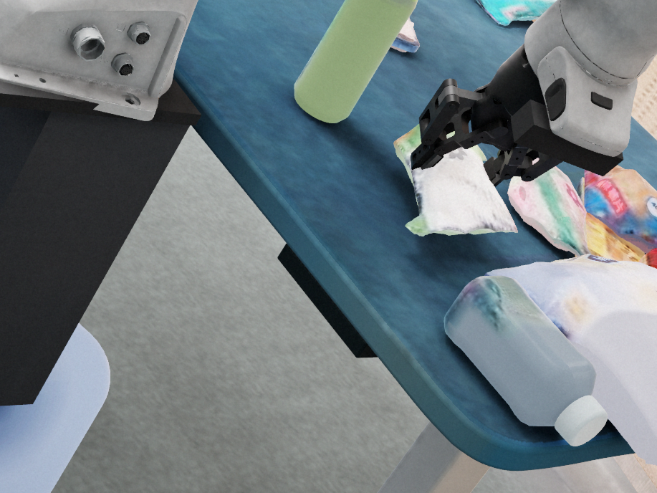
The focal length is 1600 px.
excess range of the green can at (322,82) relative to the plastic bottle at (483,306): 0.21 m
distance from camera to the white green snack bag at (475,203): 1.36 m
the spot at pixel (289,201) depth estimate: 1.30 m
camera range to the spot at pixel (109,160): 1.32 m
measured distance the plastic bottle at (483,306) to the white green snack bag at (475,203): 0.16 m
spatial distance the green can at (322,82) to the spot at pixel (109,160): 0.22 m
